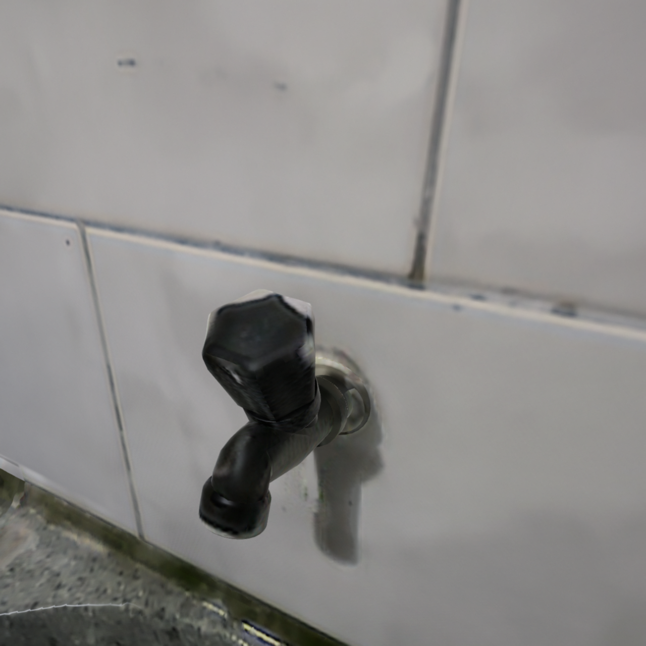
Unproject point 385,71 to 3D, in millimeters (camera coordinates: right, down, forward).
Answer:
(18, -73, 129)

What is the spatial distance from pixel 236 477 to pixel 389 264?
0.271 feet

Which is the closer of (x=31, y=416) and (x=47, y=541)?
(x=31, y=416)

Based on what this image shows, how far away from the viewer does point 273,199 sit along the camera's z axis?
0.161m

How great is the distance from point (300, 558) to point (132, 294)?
159mm

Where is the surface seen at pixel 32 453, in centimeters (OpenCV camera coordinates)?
(-21.0, 9.5, 32.2)

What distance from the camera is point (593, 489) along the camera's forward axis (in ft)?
0.494

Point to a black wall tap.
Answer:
[262, 445]

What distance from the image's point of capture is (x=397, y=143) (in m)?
0.135

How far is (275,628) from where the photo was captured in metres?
0.263

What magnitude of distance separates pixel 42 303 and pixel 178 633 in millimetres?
220

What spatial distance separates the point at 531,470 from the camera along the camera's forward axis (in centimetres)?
15.8

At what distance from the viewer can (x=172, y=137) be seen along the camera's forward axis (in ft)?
0.555

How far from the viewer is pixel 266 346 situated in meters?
0.114

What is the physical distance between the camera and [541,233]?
0.128 m

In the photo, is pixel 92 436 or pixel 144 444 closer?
pixel 144 444

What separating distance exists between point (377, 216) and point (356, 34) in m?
0.052

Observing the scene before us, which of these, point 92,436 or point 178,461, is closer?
point 178,461
